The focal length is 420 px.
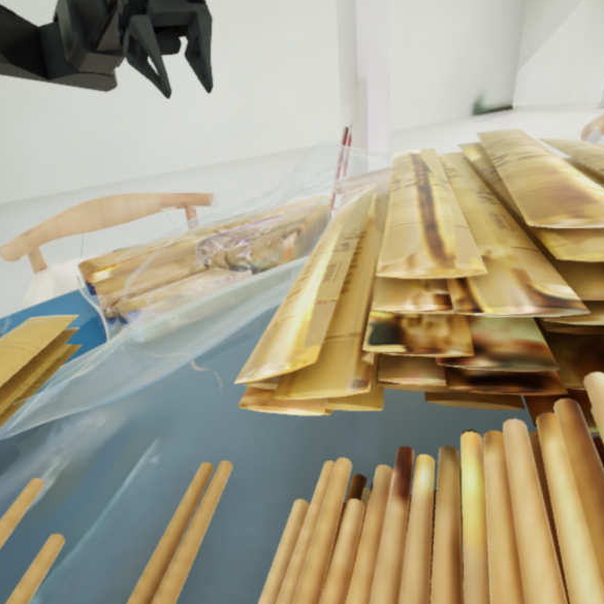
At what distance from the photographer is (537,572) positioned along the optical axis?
0.065m

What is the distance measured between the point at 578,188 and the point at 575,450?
13.2cm

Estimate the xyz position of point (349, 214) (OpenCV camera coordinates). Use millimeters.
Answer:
(33, -61, 307)

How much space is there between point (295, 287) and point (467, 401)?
95mm

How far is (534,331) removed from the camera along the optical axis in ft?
0.467

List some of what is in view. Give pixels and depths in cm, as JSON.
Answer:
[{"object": "chopstick sleeve", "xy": [543, 202], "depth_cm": 16.5}]

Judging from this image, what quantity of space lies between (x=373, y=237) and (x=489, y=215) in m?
0.077

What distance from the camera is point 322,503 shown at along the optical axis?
0.112 meters

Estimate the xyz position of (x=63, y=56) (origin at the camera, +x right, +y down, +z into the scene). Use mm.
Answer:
(-414, -422, 723)

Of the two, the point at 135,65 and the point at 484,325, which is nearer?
the point at 484,325

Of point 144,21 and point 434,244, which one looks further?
point 144,21

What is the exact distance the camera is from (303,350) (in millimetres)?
145

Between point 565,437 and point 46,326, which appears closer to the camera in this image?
point 565,437

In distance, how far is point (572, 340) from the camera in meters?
0.153

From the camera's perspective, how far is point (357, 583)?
0.084 metres

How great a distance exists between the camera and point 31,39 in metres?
0.704

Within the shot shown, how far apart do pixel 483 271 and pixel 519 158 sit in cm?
14.1

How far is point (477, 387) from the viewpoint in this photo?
132mm
